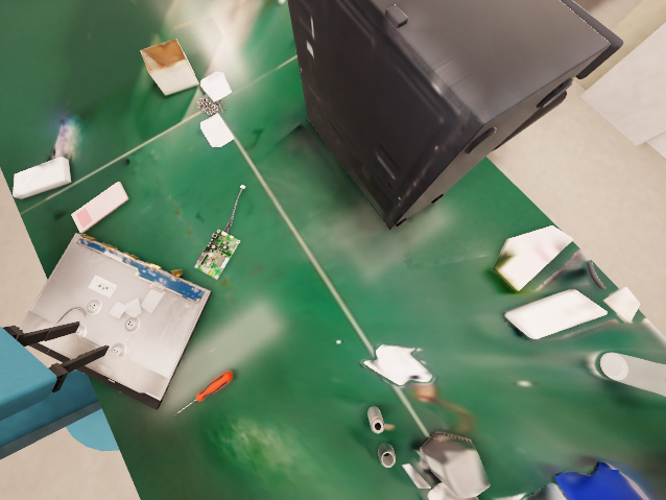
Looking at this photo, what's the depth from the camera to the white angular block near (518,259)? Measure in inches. 20.2 inches
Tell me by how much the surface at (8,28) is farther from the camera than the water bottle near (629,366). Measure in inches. 11.1 inches
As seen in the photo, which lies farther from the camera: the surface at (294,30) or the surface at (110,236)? The surface at (110,236)
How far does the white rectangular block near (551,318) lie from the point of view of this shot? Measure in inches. 18.8 inches
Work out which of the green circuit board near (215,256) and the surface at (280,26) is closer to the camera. The green circuit board near (215,256)
